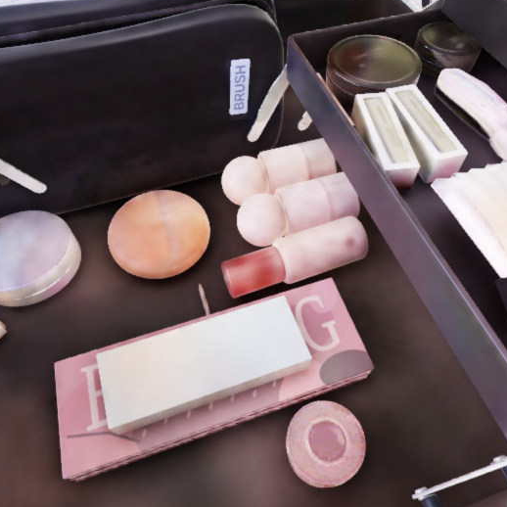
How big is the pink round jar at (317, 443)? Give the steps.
Real size ~ 4.2 cm
Edge pixels: (286, 443), (364, 443)
Apparent size = 364 - 286 = 78 px
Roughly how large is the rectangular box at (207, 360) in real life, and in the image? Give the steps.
Real size ~ 11.4 cm
Edge pixels: (102, 396), (299, 330)
Apparent size = sqrt((299 - 102)**2 + (396 - 330)**2) = 208 px
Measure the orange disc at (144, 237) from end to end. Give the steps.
Real size ~ 7.6 cm
Edge pixels: (108, 247), (208, 222)
Apparent size = sqrt((208 - 108)**2 + (247 - 222)**2) = 103 px
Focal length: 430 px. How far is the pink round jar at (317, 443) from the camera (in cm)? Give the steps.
Distance from the camera = focal length * real size / apparent size = 430 * 4.2 / 78 = 23.2 cm
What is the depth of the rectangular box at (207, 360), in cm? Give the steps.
Distance from the camera = focal length * real size / apparent size = 430 * 11.4 / 208 = 23.6 cm
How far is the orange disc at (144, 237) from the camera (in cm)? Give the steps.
Distance from the camera = focal length * real size / apparent size = 430 * 7.6 / 103 = 31.7 cm
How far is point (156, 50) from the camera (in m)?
0.27
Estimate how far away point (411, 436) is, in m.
0.26
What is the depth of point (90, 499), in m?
0.24
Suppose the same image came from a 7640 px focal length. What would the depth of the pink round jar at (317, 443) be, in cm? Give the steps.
Distance from the camera = focal length * real size / apparent size = 7640 * 4.2 / 78 = 411.4 cm
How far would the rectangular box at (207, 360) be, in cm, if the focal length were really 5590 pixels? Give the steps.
Distance from the camera = focal length * real size / apparent size = 5590 * 11.4 / 208 = 306.4 cm
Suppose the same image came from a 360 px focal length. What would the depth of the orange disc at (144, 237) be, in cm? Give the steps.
Distance from the camera = focal length * real size / apparent size = 360 * 7.6 / 103 = 26.6 cm
